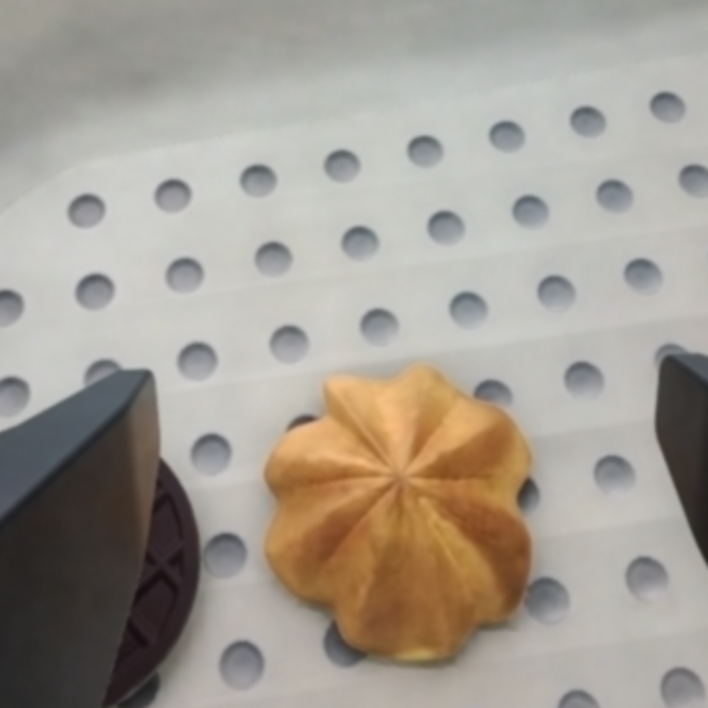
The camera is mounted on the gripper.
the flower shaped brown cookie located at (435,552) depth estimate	14 centimetres
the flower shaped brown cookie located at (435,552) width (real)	4 centimetres
